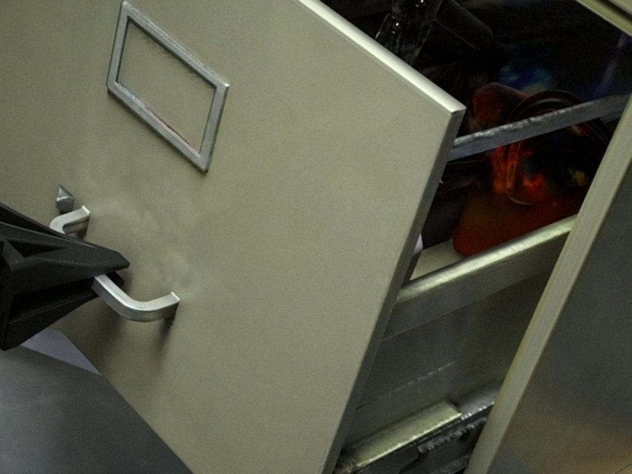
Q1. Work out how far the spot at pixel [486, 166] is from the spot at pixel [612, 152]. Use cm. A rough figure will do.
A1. About 25 centimeters

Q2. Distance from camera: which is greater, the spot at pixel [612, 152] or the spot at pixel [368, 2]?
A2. The spot at pixel [368, 2]

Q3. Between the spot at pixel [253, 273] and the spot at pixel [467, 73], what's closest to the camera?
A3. The spot at pixel [253, 273]

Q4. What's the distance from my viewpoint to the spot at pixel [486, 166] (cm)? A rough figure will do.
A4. About 97 centimeters

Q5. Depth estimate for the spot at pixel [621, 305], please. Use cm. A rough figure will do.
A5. About 83 centimeters

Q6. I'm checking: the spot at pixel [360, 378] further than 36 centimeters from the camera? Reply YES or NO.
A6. YES

